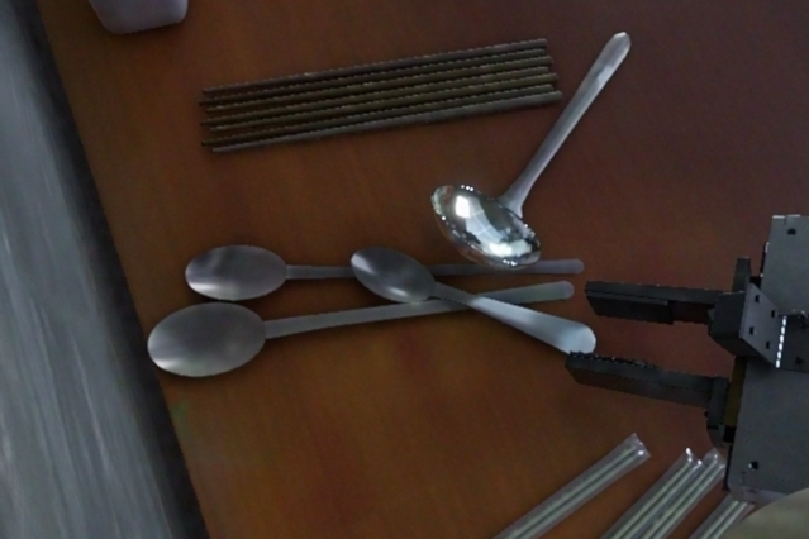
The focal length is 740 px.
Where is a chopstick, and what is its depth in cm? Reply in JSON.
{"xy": [507, 65], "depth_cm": 48.9}
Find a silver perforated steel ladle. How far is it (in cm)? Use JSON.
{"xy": [500, 241], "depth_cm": 45.2}
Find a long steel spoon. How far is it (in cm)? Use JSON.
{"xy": [212, 333], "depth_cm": 40.7}
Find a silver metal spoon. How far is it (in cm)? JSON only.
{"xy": [561, 334], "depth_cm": 43.9}
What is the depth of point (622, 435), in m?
0.43
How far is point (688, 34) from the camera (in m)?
0.53
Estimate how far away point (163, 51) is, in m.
0.46
